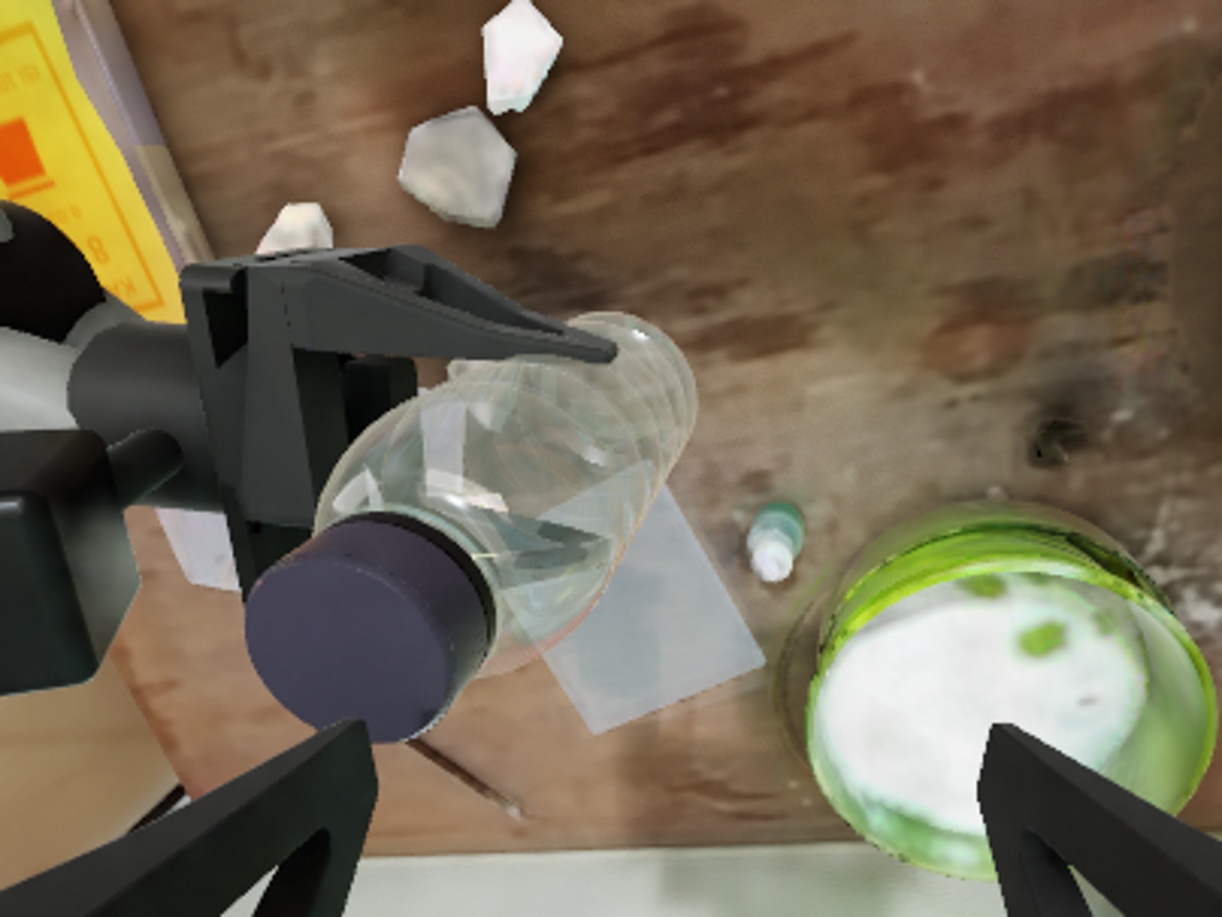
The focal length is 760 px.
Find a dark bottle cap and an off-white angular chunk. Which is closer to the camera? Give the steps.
Dark bottle cap: at (412, 609), depth ≈ 12.4 cm
Off-white angular chunk: at (464, 186), depth ≈ 30.3 cm
Depths: 12.4 < 30.3
Answer: dark bottle cap
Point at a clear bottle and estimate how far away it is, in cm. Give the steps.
Pixel: (582, 455)
Opposite edges: (433, 387), (624, 553)
Span in the image = √((624 - 433)² + (553 - 387)²) = 253 px
Physical span ≈ 5.7 cm
Depth = focal length · physical span / span in the image = 760 · 5.7 / 253 = 17.1 cm
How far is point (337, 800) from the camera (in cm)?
9.9
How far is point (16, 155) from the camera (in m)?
0.32
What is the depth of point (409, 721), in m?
0.13
